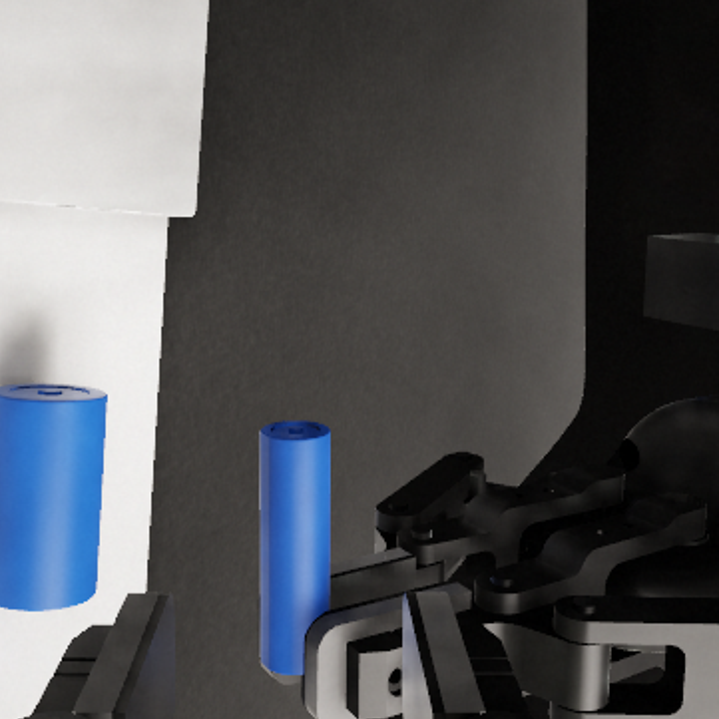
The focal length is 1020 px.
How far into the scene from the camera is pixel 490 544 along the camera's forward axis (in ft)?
0.834

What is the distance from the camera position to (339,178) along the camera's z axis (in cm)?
47.7

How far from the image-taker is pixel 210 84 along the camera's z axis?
37.9cm

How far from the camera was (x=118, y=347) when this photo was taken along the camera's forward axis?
341 mm

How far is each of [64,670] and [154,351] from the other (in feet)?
0.720

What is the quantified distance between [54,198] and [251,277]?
5.51 inches

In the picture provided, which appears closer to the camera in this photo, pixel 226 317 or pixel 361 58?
pixel 226 317

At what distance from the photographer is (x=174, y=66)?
32.8 centimetres

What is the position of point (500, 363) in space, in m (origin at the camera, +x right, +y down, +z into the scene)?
(0.097, 0.002, 0.708)

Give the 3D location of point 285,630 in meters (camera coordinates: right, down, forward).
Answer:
(-0.015, 0.054, 0.209)

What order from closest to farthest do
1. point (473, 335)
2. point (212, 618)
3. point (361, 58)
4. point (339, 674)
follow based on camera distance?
point (339, 674)
point (212, 618)
point (361, 58)
point (473, 335)

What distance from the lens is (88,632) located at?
0.515 ft

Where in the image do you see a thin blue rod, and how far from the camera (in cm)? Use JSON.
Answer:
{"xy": [309, 492], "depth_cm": 20.3}

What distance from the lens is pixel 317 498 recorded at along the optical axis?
0.672 feet

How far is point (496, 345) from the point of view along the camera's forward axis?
0.697 metres

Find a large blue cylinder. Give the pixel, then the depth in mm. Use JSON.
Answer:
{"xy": [34, 566], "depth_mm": 281}

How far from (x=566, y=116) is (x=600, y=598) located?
0.625 metres

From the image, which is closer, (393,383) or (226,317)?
(226,317)

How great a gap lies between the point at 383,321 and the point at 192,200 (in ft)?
0.676
